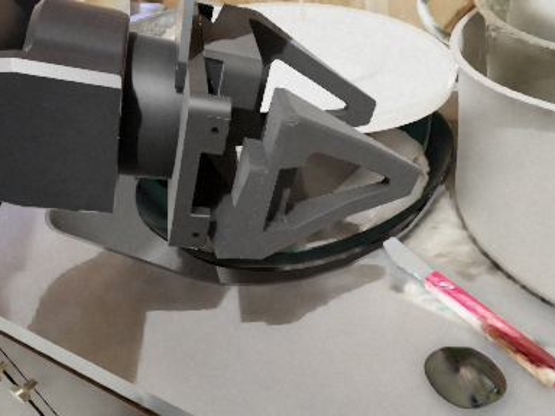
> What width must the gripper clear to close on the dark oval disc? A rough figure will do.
roughly 5 cm
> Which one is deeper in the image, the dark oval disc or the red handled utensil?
the red handled utensil
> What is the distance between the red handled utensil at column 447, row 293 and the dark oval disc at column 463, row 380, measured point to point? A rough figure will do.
roughly 7 cm
